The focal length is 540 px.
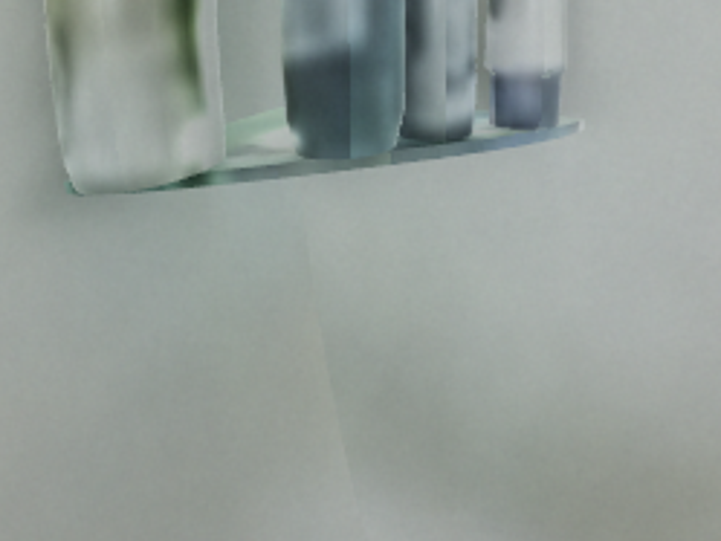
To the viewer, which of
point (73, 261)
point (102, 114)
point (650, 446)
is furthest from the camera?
point (650, 446)

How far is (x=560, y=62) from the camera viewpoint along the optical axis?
0.26 m

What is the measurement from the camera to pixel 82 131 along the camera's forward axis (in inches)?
8.33

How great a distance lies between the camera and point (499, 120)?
0.28 meters

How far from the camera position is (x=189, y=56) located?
0.22 meters

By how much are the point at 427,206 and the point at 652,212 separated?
0.16m

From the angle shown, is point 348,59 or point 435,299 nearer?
point 348,59

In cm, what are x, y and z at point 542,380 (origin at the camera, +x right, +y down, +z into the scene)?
(14.4, 9.1, 40.9)

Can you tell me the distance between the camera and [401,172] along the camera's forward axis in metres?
0.39

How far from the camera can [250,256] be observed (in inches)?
16.16

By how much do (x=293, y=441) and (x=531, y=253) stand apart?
0.29 m

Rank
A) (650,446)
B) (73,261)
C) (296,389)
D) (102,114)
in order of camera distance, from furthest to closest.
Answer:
1. (296,389)
2. (650,446)
3. (73,261)
4. (102,114)

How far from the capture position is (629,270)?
0.33m

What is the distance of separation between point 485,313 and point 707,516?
0.960ft

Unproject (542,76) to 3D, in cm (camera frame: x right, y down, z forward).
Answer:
(9.5, -10.4, 26.2)

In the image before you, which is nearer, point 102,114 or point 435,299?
point 102,114

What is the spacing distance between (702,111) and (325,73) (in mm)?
224

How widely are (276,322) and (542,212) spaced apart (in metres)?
0.24

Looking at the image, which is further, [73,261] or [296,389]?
[296,389]

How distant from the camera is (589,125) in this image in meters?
0.31

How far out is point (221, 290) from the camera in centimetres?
38.8

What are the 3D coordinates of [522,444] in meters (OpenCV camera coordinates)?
(0.140, 0.159, 0.451)

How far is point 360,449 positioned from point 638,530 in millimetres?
302
